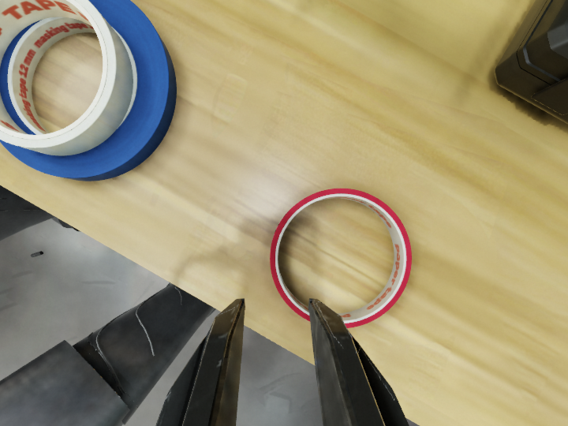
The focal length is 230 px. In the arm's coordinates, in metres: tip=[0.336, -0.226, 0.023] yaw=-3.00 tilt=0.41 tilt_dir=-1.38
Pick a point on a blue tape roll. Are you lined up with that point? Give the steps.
Blue tape roll: pixel (124, 19)
Spot straight below the gripper: (276, 277)
Error right in the picture ≈ -0.092 m
Error up in the picture ≈ 0.156 m
Picture right, in the arm's axes = (cos(yaw), sin(yaw)) = (cos(-3.00), sin(-3.00)) = (-0.990, -0.141)
Picture up, in the arm's axes = (-sin(yaw), cos(yaw)) = (0.141, -0.990)
Move = error right · picture right + error up · picture up = -0.092 · (-0.990, -0.141) + 0.156 · (0.141, -0.990) = (0.113, -0.141) m
New position = tip + move = (0.336, -0.226) + (0.113, -0.141) = (0.449, -0.367) m
Distance to move = √(0.113² + (-0.141)²) = 0.181 m
Lined up (within 0.02 m)? 0.181 ≥ 0.02, so no
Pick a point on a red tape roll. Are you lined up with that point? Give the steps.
Red tape roll: pixel (399, 235)
Spot straight below the gripper: (276, 277)
Error right in the picture ≈ 0.074 m
Error up in the picture ≈ 0.026 m
Picture right, in the arm's axes = (cos(yaw), sin(yaw)) = (cos(-3.00), sin(-3.00)) = (-0.990, -0.141)
Picture up, in the arm's axes = (-sin(yaw), cos(yaw)) = (0.141, -0.990)
Move = error right · picture right + error up · picture up = 0.074 · (-0.990, -0.141) + 0.026 · (0.141, -0.990) = (-0.070, -0.036) m
New position = tip + move = (0.336, -0.226) + (-0.070, -0.036) = (0.266, -0.262) m
Distance to move = √((-0.070)² + (-0.036)²) = 0.079 m
Lined up (within 0.02 m)? 0.079 ≥ 0.02, so no
